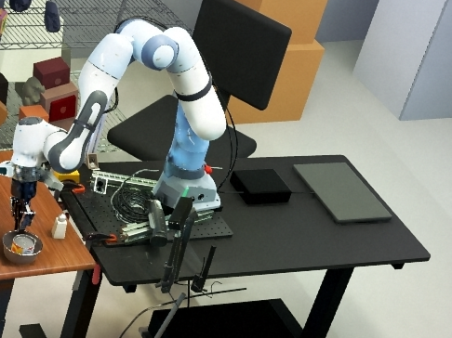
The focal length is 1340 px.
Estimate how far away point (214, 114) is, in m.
4.013
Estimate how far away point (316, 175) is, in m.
4.724
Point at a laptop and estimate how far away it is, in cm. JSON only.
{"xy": [332, 191], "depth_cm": 466.1}
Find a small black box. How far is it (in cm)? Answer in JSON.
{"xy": [266, 190], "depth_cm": 449.7}
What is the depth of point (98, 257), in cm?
404.7
